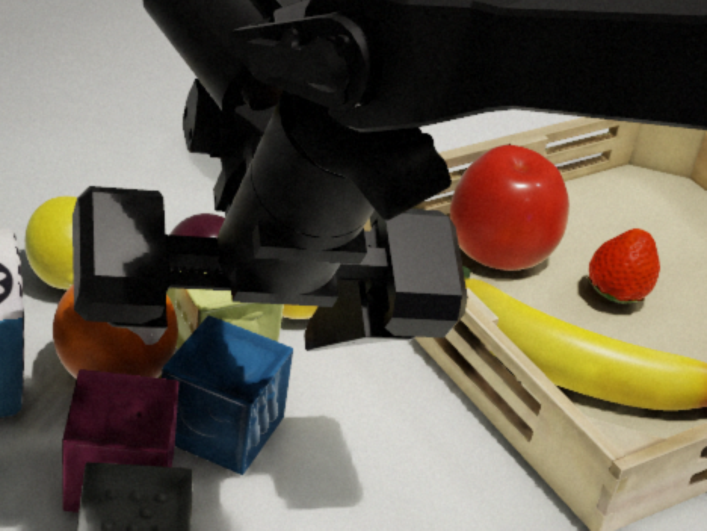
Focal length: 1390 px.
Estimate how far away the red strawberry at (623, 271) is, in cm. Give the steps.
Real span ≈ 4.7 cm
Opposite edges: (601, 294), (654, 240)
Apparent span = √((654 - 601)² + (294 - 240)²) = 76 px
Distance from the camera = focal length · real span / apparent span = 1390 · 4.7 / 76 = 86.0 cm
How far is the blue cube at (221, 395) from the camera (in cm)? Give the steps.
Real span ≈ 7.6 cm
Opposite edges: (197, 456), (248, 329)
Apparent span = √((248 - 197)² + (456 - 329)²) = 137 px
Distance from the camera = focal length · real span / apparent span = 1390 · 7.6 / 137 = 77.1 cm
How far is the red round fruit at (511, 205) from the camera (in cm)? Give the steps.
Real span ≈ 8.1 cm
Opposite edges: (483, 264), (538, 152)
Apparent span = √((538 - 483)² + (264 - 152)²) = 125 px
Distance from the camera = focal length · real span / apparent span = 1390 · 8.1 / 125 = 90.1 cm
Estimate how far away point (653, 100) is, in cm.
42.3
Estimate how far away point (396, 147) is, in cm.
53.3
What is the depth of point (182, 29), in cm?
58.1
